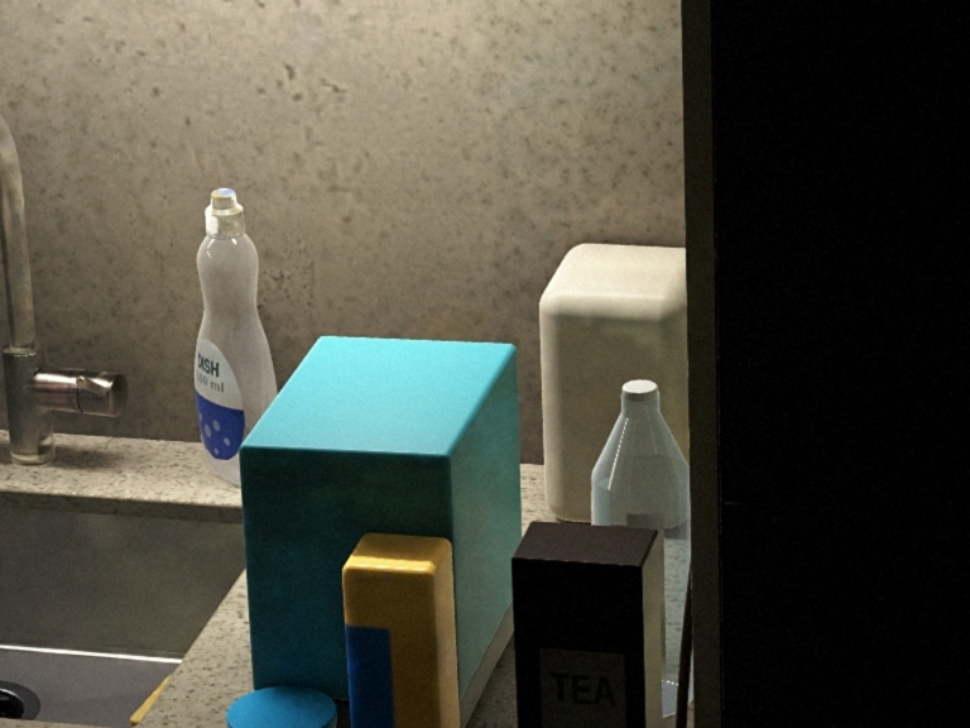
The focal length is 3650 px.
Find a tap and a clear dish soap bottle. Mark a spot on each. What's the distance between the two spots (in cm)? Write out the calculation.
Tap: pixel (22, 379), depth ~ 320.1 cm
Clear dish soap bottle: pixel (230, 292), depth ~ 311.0 cm
Difference in the image plane ~ 20.3 cm
Depth difference = 320.1 - 311.0 = 9.1 cm
Total distance = sqrt(difference in the image plane**2 + depth difference**2) = sqrt(20.3**2 + 9.1**2) = 22.2 cm
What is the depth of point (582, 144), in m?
3.067
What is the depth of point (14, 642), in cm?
324.5
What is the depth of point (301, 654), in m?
2.728
